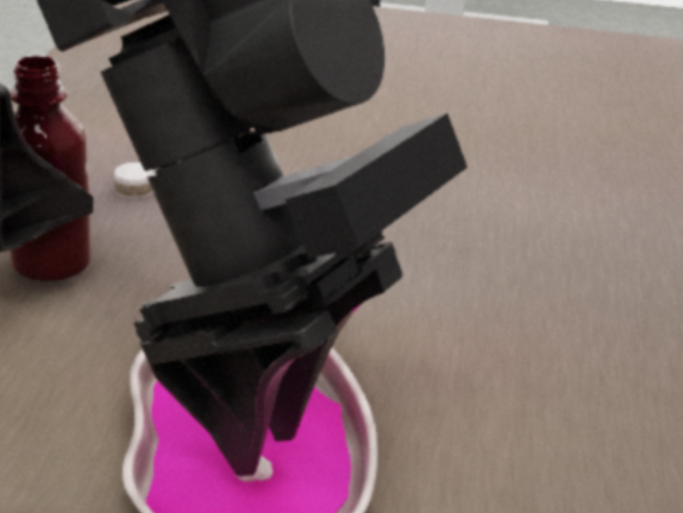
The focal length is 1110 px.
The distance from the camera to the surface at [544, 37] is 120 cm.
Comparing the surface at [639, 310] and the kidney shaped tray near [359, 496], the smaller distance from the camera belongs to the kidney shaped tray near [359, 496].
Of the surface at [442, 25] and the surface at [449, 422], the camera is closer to the surface at [449, 422].
